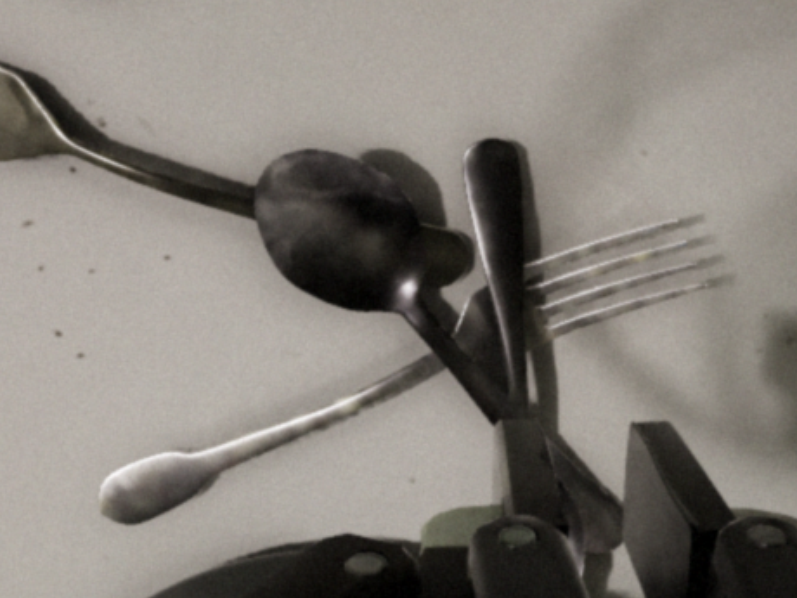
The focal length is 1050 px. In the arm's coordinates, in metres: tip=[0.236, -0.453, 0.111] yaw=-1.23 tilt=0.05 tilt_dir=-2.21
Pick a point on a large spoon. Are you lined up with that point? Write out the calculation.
Large spoon: pixel (357, 241)
Going straight down, the gripper lands at: (498, 272)
Gap right in the image ≈ -0.037 m
Gap up in the image ≈ 0.007 m
Image right, in the arm's axes = (cos(yaw), sin(yaw)) = (cos(-1.23), sin(-1.23)) = (0.334, -0.942)
Image up, in the arm's axes = (-sin(yaw), cos(yaw)) = (0.942, 0.334)
Move = gap right × image right + gap up × image up = -0.037 × (0.334, -0.942) + 0.007 × (0.942, 0.334) = (-0.006, 0.037) m
New position = tip + move = (0.236, -0.453) + (-0.006, 0.037) = (0.230, -0.416) m
Distance to move = √((-0.006)² + 0.037²) = 0.037 m
Lined up (within 0.02 m)? 0.037 ≥ 0.02, so no
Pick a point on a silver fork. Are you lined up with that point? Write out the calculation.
Silver fork: pixel (170, 474)
Going straight down, the gripper lands at: (498, 272)
Gap right in the image ≈ -0.090 m
Gap up in the image ≈ -0.062 m
Image right, in the arm's axes = (cos(yaw), sin(yaw)) = (cos(-1.23), sin(-1.23)) = (0.334, -0.942)
Image up, in the arm's axes = (-sin(yaw), cos(yaw)) = (0.942, 0.334)
Move = gap right × image right + gap up × image up = -0.090 × (0.334, -0.942) + (-0.062) × (0.942, 0.334) = (-0.088, 0.064) m
New position = tip + move = (0.236, -0.453) + (-0.088, 0.064) = (0.148, -0.389) m
Distance to move = √((-0.088)² + 0.064²) = 0.109 m
Lined up (within 0.02 m)? 0.109 ≥ 0.02, so no
